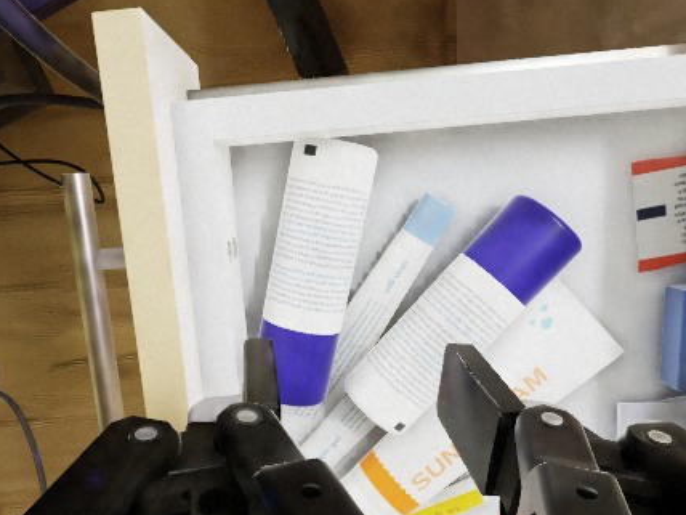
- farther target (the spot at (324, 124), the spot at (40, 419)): the spot at (40, 419)
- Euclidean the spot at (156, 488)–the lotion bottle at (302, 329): 6.9 in
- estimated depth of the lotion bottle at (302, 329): 11.0 in
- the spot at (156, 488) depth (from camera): 4.1 in
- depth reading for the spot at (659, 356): 12.9 in
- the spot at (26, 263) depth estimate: 39.2 in
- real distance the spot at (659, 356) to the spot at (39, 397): 39.0 in
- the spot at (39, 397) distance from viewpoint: 40.3 in
